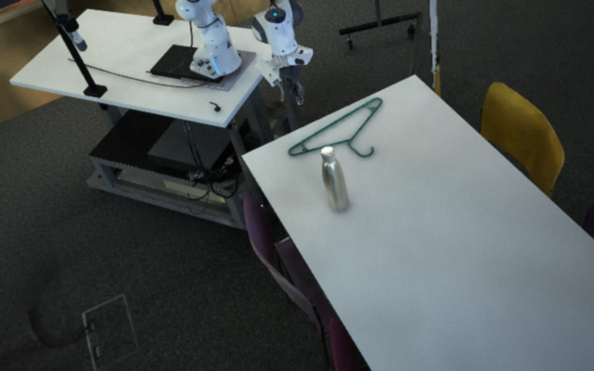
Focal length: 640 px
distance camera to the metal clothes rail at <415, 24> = 12.4 ft
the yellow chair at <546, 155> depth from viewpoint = 7.2 ft
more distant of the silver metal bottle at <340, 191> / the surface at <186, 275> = the surface at <186, 275>
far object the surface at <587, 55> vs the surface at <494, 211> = the surface at <587, 55>
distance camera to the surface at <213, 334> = 9.0 ft
